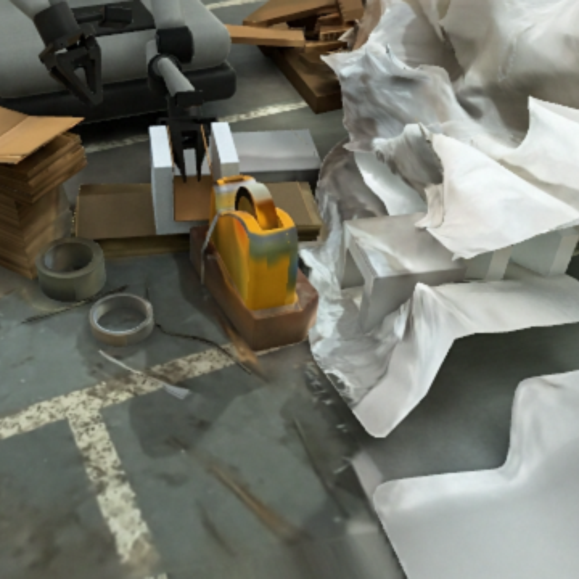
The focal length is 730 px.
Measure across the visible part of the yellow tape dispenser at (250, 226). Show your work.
True span ~ 20.8 cm
Edge pixels: (225, 176), (288, 303)
Apparent span = sqrt((288 - 225)**2 + (303 - 176)**2) = 142 px
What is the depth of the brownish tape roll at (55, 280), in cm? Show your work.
True span ~ 10.0 cm
Edge pixels: (37, 274), (104, 263)
Apparent span = sqrt((104 - 37)**2 + (274 - 263)**2) = 68 px
Distance from the camera = focal length * true span / apparent span = 730 * 10.0 / 68 = 107.4 cm
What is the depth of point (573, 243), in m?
0.994
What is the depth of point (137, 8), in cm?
144.1
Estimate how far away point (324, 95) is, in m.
1.524
